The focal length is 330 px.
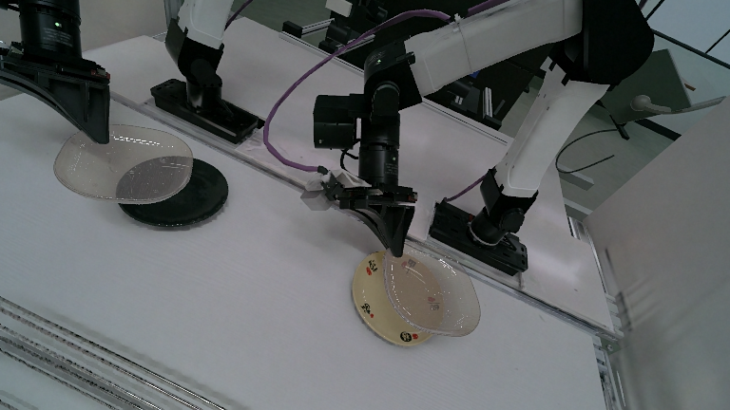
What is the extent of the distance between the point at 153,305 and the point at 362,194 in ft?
0.980

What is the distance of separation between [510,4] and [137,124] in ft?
2.084

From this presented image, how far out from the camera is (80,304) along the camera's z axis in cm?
38.6

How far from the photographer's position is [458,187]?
2.534 feet

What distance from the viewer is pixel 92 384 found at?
319 mm

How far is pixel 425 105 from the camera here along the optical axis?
99.6cm

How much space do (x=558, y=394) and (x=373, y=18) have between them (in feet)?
3.803

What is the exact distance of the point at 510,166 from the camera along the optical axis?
50.5 centimetres

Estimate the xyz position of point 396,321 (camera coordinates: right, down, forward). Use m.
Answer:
(0.048, 0.177, 0.496)

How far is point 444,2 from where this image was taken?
4.579 feet

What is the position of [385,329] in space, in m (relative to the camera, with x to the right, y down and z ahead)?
(0.030, 0.183, 0.477)

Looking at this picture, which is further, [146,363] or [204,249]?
[204,249]

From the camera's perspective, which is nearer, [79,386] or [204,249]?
[79,386]

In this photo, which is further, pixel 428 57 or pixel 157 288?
pixel 157 288

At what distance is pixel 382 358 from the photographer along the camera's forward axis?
454 mm

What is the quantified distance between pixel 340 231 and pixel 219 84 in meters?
0.350

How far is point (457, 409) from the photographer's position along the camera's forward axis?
439 mm
